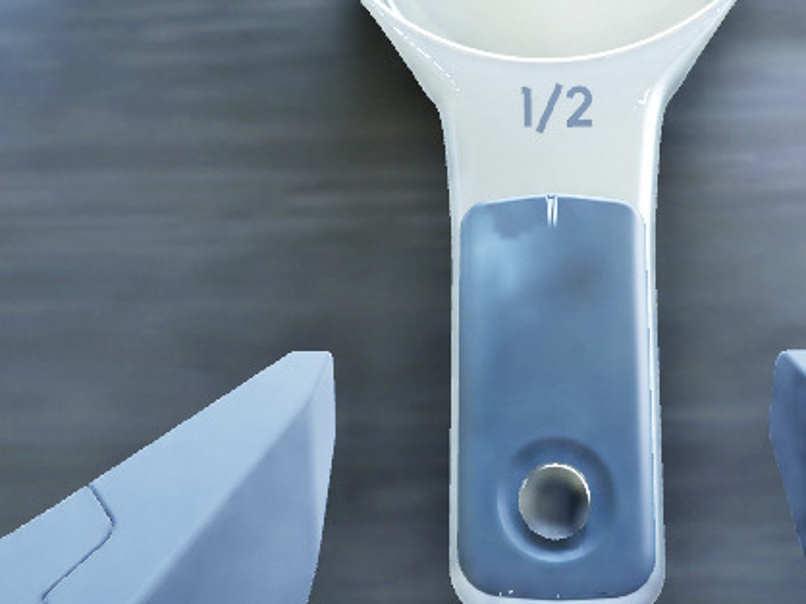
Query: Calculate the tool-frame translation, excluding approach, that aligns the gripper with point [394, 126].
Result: 0.022 metres to the left; 0.012 metres up
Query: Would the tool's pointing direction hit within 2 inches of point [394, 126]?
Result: yes
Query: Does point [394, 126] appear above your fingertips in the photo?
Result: yes
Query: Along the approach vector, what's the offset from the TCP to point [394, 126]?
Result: 0.067 metres
